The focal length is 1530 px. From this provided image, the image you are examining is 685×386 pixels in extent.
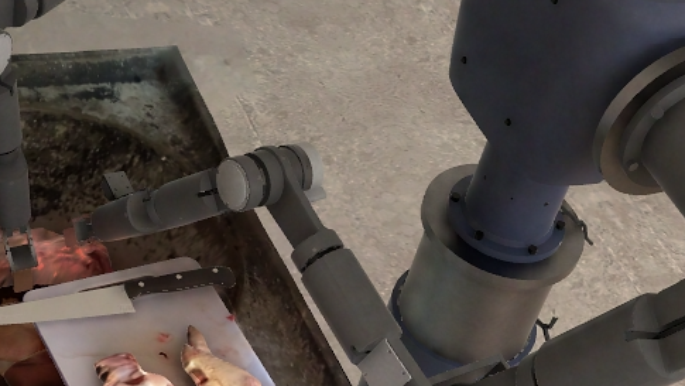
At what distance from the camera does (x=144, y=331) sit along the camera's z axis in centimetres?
160.1

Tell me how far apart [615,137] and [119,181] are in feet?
1.940

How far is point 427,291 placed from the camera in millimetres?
1727

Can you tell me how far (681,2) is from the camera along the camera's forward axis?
1371 millimetres

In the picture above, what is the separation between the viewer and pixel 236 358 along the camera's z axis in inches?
63.04

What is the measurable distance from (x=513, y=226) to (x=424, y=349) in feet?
0.646

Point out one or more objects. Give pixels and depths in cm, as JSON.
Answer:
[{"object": "knife", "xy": [43, 310], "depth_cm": 158.3}]

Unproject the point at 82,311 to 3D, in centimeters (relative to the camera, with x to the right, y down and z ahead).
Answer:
(-27.2, 12.4, 159.3)

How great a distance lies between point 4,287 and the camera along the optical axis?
6.054 feet

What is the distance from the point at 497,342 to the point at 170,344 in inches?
15.13

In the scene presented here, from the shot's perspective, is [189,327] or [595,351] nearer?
[595,351]

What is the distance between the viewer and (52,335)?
156.8 centimetres

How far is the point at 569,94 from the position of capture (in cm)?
143.3

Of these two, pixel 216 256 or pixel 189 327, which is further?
pixel 216 256

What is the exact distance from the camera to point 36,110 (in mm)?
1833

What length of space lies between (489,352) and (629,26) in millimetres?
511

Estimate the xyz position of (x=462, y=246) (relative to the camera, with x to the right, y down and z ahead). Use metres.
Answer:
(0.130, 0.058, 1.663)
